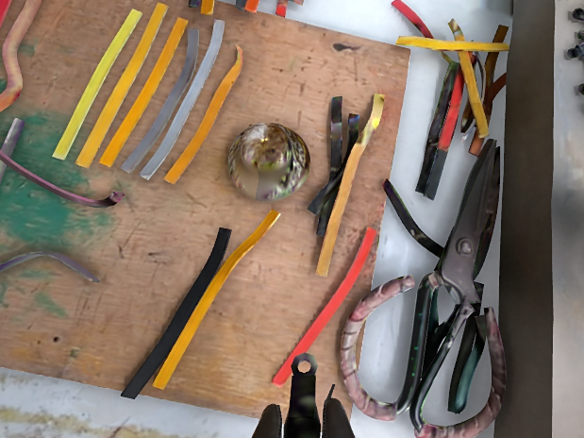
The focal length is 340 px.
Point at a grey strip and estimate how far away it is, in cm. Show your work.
Pixel: (175, 91)
Edge pixels: (130, 174), (198, 34)
Size in the image = √((198 − 130)² + (174 − 34)²) = 156 px
Real size ≈ 12.8 cm
Depth = focal length × real size ÷ size in the image = 340 × 12.8 ÷ 156 = 27.9 cm
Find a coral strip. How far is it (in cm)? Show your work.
Pixel: (365, 245)
Edge pixels: (278, 386), (375, 231)
Size in the image = √((375 − 278)² + (386 − 231)²) = 183 px
Real size ≈ 13.3 cm
Depth = focal length × real size ÷ size in the image = 340 × 13.3 ÷ 183 = 24.7 cm
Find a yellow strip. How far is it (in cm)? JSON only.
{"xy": [460, 44], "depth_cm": 29.1}
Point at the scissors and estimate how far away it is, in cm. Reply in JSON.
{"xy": [485, 181], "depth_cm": 27.9}
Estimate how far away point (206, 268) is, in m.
0.25
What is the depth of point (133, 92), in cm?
27.2
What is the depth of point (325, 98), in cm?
28.6
